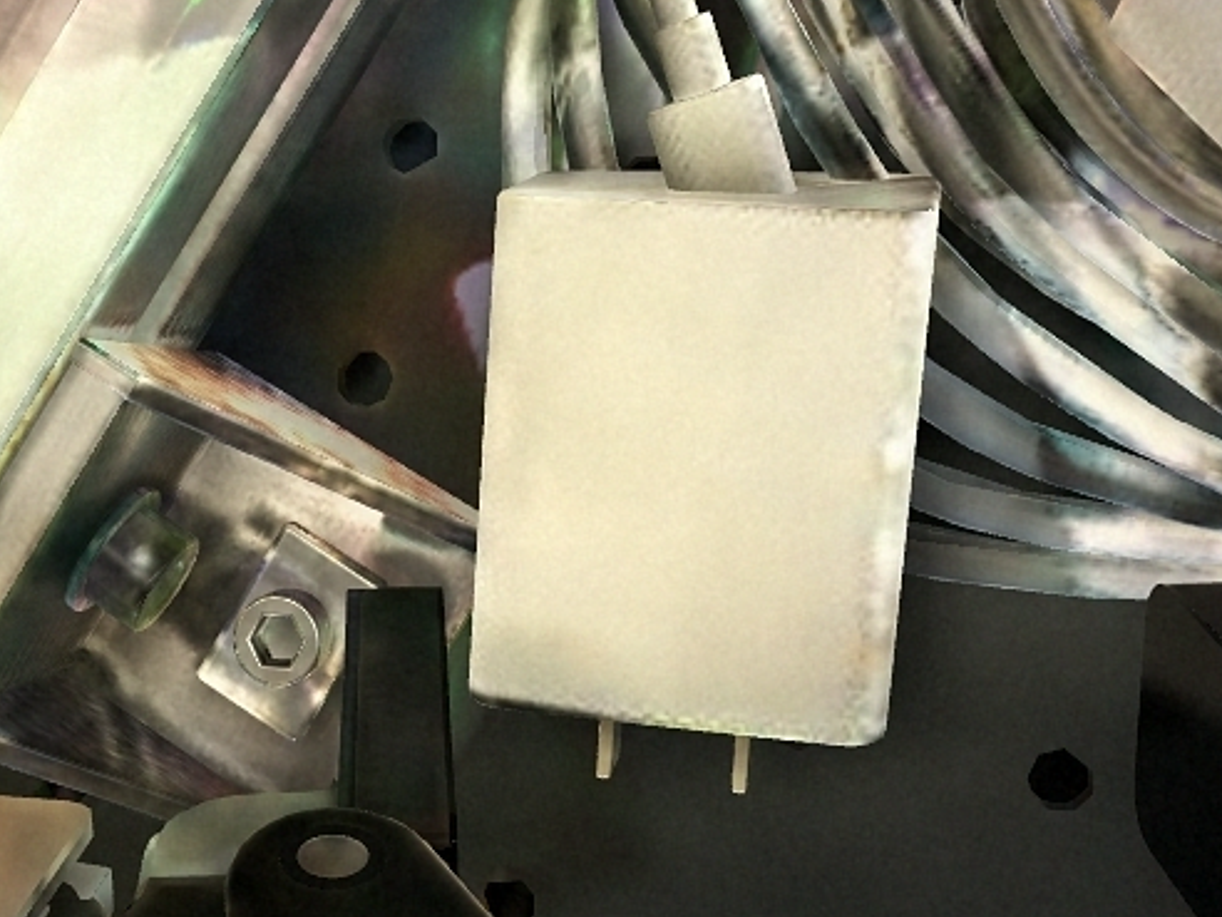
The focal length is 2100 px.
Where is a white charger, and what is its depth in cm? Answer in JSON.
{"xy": [647, 585], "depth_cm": 18.3}
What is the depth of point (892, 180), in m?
0.190
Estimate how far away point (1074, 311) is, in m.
0.204
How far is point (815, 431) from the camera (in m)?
0.177
